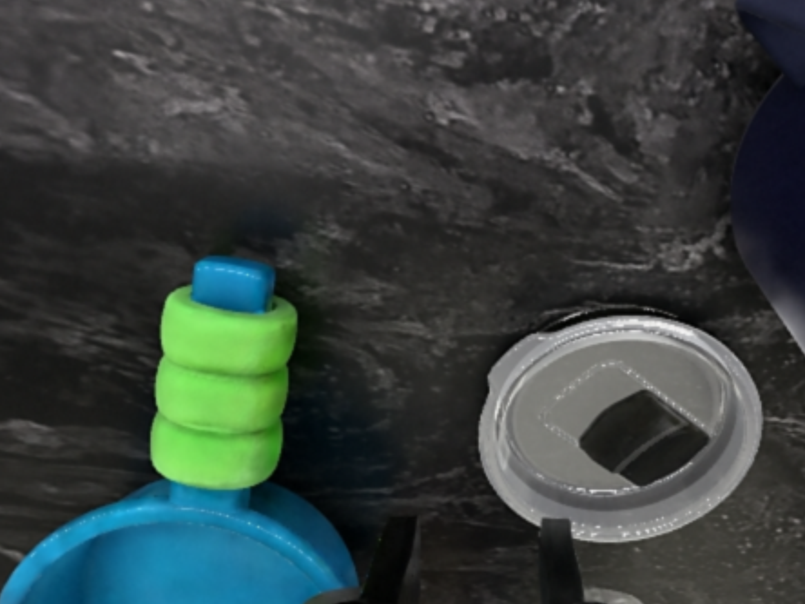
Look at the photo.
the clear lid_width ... 3.4 in
